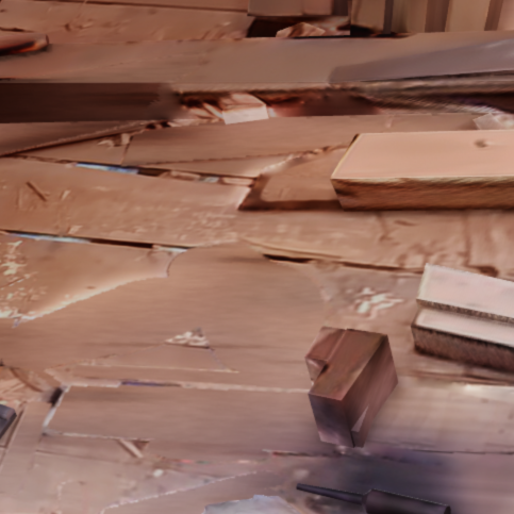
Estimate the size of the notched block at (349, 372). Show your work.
Physical span ≈ 14.7 cm
Edges: (343, 445), (354, 329)
Apparent span = √((354 − 343)² + (445 − 329)²) = 117 px
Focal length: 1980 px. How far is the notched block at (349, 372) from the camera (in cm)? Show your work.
Depth = focal length × physical span ÷ apparent span = 1980 × 14.7 ÷ 117 = 248.8 cm
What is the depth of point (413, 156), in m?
2.74
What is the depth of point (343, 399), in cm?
242.8
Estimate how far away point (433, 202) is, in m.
2.74
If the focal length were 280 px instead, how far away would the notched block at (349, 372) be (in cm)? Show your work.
Depth = focal length × physical span ÷ apparent span = 280 × 14.7 ÷ 117 = 35.2 cm
